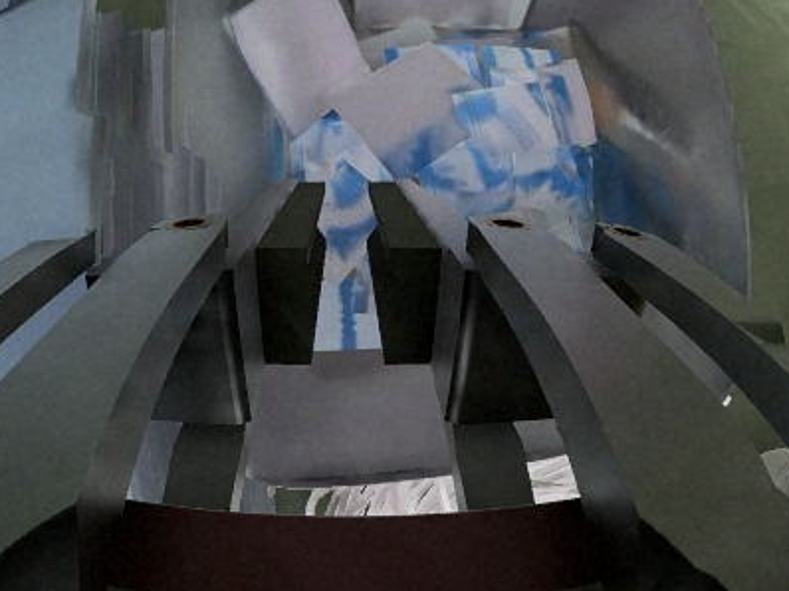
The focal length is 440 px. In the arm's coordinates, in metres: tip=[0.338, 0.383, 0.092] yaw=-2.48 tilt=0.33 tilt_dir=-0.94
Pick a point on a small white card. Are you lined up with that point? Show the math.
Small white card: pixel (324, 62)
Spot straight below the gripper: (346, 219)
Error right in the image: about -0.007 m
Error up in the image: about 0.047 m
Image right, in the arm's axes = (cos(yaw), sin(yaw)) = (cos(-2.48), sin(-2.48)) = (-0.789, -0.614)
Image up, in the arm's axes = (-sin(yaw), cos(yaw)) = (0.614, -0.789)
Move = error right * image right + error up * image up = -0.007 * (-0.789, -0.614) + 0.047 * (0.614, -0.789) = (0.034, -0.033) m
New position = tip + move = (0.338, 0.383) + (0.034, -0.033) = (0.372, 0.350) m
Length of the move = sqrt(0.034^2 + (-0.033)^2) = 0.047 m
Lined up (within 0.02 m)? 0.047 >= 0.02, so no
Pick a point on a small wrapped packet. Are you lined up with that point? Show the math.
Small wrapped packet: pixel (560, 183)
Spot straight below the gripper: (346, 219)
Error right in the image: about 0.068 m
Error up in the image: about 0.014 m
Image right, in the arm's axes = (cos(yaw), sin(yaw)) = (cos(-2.48), sin(-2.48)) = (-0.789, -0.614)
Image up, in the arm's axes = (-sin(yaw), cos(yaw)) = (0.614, -0.789)
Move = error right * image right + error up * image up = 0.068 * (-0.789, -0.614) + 0.014 * (0.614, -0.789) = (-0.045, -0.053) m
New position = tip + move = (0.338, 0.383) + (-0.045, -0.053) = (0.293, 0.330) m
Length of the move = sqrt((-0.045)^2 + (-0.053)^2) = 0.070 m
Lined up (within 0.02 m)? 0.070 >= 0.02, so no
